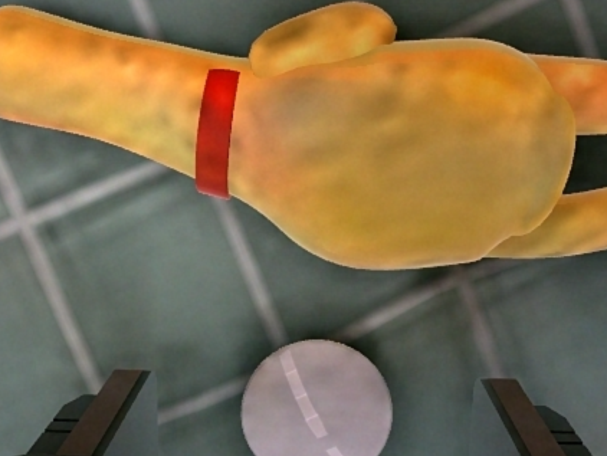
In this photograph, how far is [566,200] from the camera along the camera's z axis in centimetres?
15.0

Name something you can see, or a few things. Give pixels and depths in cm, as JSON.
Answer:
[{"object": "white round disc", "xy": [335, 404], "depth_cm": 15.9}, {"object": "yellow rubber chicken", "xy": [456, 112], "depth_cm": 13.4}]

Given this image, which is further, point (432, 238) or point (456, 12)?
point (456, 12)

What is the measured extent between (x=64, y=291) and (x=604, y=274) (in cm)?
10.8

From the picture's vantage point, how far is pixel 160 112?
144 mm

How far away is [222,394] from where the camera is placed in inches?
6.73

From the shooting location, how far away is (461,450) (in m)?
0.171

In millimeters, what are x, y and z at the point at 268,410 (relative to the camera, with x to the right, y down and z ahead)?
(-7, 35, 161)

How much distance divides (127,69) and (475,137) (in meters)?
0.060

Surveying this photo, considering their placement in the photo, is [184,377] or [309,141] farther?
[184,377]

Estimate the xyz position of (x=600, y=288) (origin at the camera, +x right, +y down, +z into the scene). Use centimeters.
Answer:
(6.0, 1.2, 16.7)

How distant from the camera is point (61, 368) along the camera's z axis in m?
0.171

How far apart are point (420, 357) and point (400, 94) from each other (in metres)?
0.059

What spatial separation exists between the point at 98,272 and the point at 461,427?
0.080m

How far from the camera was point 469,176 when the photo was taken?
0.134 metres

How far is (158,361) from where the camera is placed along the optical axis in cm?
17.0

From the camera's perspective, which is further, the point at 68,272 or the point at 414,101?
the point at 68,272

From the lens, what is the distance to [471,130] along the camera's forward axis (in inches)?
5.26
